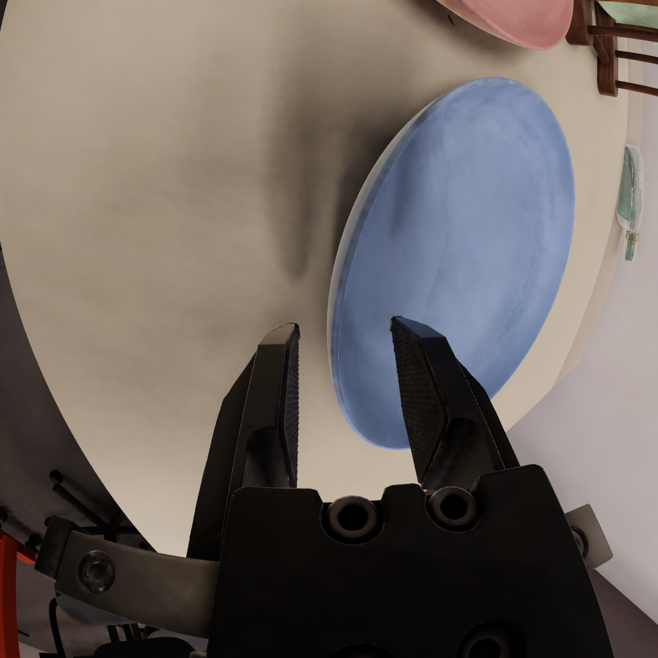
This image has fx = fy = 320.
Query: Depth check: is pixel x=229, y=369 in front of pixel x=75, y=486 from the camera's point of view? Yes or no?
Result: yes
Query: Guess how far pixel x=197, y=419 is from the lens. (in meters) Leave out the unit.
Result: 0.116
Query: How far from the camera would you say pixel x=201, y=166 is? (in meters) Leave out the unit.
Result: 0.077
